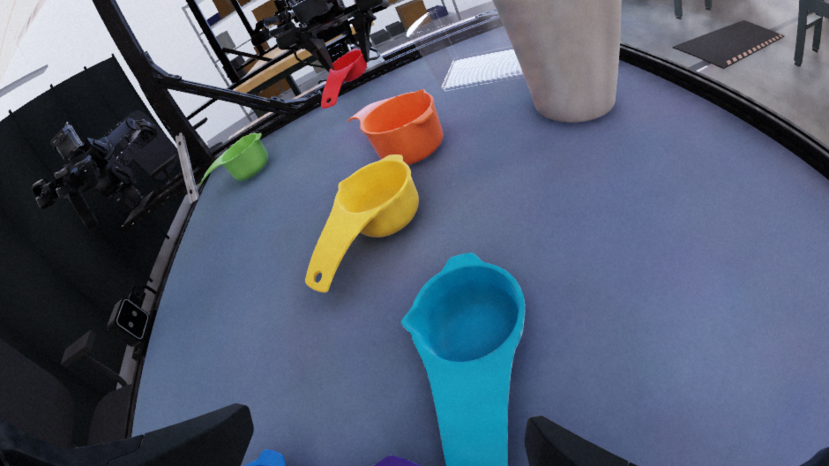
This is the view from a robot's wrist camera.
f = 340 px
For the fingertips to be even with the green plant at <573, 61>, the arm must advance 0.186 m.
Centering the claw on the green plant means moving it 0.146 m right and 0.191 m up.
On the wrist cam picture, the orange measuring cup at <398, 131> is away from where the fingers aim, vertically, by 0.136 m up.
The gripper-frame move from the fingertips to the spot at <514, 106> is 0.121 m right, 0.179 m up and 0.305 m forward.
